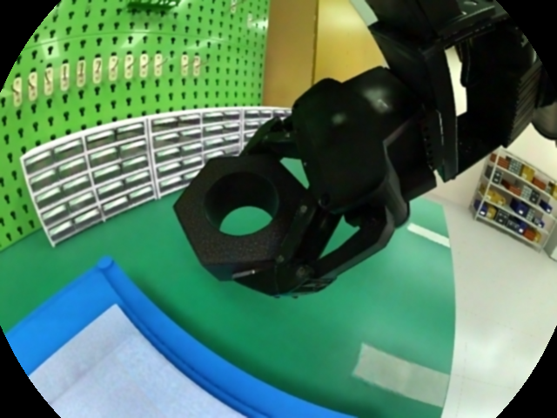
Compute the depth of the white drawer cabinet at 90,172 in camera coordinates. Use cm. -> 32.8
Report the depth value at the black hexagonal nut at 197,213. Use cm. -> 12.9
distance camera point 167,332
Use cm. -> 12.7
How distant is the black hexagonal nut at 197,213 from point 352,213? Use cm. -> 9.5
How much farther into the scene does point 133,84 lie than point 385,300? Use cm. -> 15.9
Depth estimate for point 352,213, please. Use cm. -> 10.6
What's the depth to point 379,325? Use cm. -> 23.7
